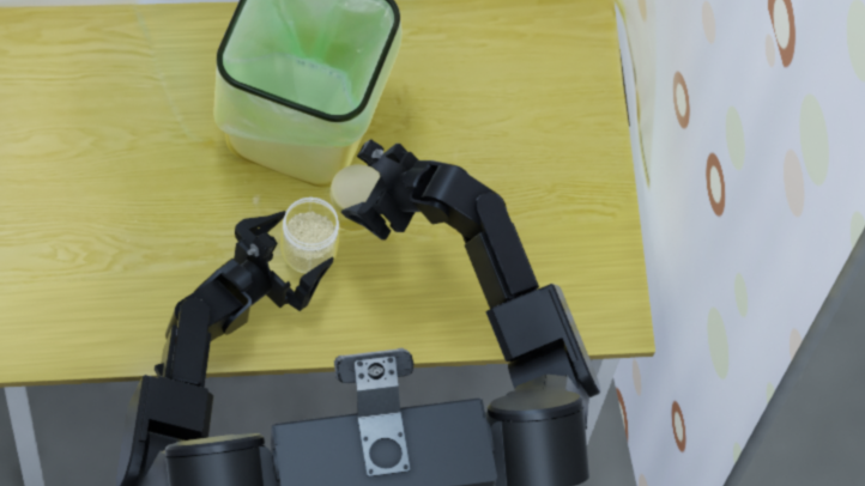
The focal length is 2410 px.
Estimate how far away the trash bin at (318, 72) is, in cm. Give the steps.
True size ≈ 23.7 cm
Edges: (222, 38), (378, 101)
Size in the image = √((378 - 222)² + (101 - 38)²) = 168 px
Distance from the camera = focal length × true size / size in the image = 2410 × 23.7 / 168 = 340.0 cm
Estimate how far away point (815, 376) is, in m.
4.485
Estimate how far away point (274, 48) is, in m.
3.581
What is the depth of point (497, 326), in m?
3.362
